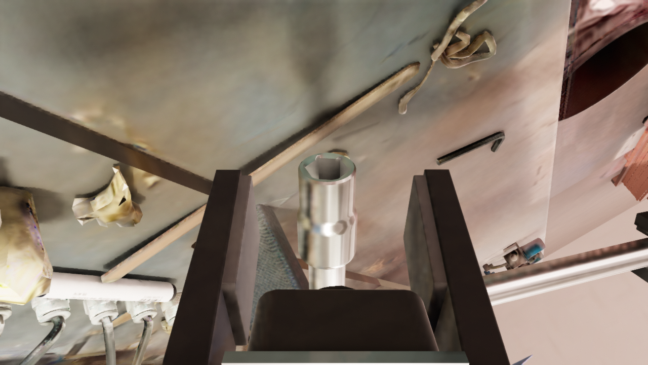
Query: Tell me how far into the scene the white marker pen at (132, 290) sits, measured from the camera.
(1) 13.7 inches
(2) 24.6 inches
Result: (1)
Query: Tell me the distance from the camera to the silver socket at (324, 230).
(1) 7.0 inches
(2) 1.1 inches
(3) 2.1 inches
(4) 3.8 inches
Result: (1)
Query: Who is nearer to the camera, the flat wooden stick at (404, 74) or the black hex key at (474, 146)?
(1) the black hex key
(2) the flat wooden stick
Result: (2)
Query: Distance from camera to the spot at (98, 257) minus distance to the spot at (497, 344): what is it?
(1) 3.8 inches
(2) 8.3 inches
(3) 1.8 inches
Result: (2)
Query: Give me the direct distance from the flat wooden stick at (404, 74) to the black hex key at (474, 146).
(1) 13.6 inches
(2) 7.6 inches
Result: (2)
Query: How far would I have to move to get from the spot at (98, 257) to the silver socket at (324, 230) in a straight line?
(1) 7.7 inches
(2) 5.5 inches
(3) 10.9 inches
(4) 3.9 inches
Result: (1)
